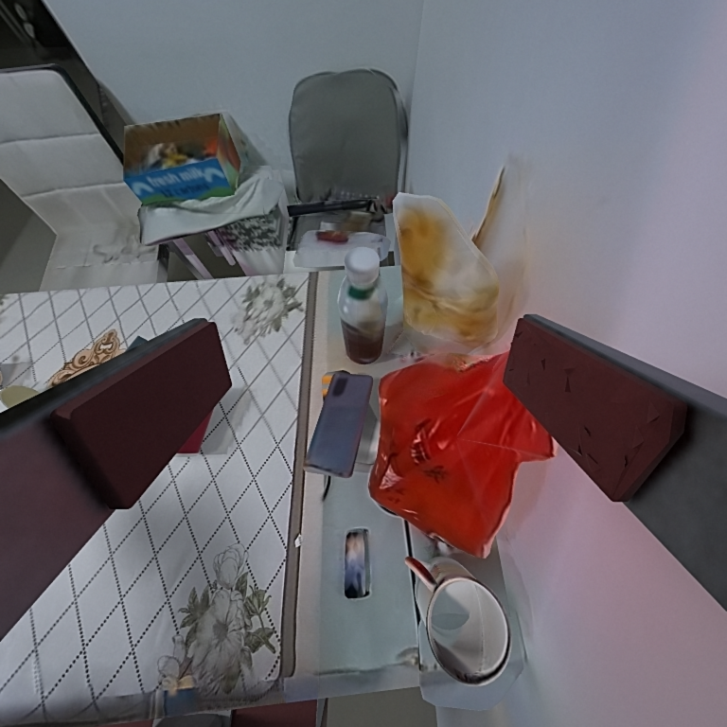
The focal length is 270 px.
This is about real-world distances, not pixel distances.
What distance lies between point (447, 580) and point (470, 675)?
0.276ft

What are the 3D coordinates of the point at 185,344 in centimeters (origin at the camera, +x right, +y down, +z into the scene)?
(-4.1, -0.5, 6.2)

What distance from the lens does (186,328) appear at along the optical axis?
6.8 cm

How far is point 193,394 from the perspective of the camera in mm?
65

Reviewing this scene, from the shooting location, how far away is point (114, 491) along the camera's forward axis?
4.5cm

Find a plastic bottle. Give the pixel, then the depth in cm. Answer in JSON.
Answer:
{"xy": [354, 307], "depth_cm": 35.7}

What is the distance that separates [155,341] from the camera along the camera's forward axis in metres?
0.060

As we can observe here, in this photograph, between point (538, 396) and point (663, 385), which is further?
point (538, 396)

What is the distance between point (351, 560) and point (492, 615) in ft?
0.624

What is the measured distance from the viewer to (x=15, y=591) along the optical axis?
0.034 m

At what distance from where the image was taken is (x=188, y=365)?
6.4 cm

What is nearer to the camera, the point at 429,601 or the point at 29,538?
the point at 29,538

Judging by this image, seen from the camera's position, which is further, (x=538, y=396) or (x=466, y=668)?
(x=466, y=668)

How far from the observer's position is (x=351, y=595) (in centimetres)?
38.5

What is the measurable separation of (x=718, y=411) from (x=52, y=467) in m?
0.092

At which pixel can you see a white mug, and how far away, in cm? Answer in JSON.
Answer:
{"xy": [486, 660], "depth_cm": 29.7}

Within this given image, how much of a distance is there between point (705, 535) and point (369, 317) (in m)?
0.348

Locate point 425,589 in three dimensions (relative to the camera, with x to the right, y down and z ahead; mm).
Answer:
(79, 287, 341)

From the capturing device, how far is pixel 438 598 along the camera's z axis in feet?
1.260
